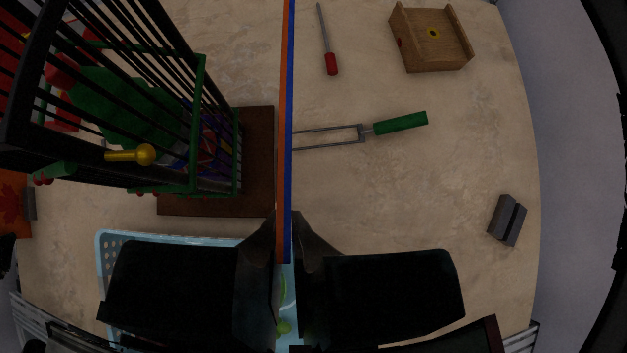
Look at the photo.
fingers to the black barred tower near (222, 199) forward along the tool axis ... 12.7 centimeters
the narrow fork near (404, 124) L/R of the fingertips ... right
fingertip-to-light brown wooden block near (430, 51) distance ... 35.2 centimeters
distance from camera to the narrow fork near (404, 124) ... 33.0 centimeters
sideways offset of the black barred tower near (222, 199) from fingertips ... left: 9.5 centimeters
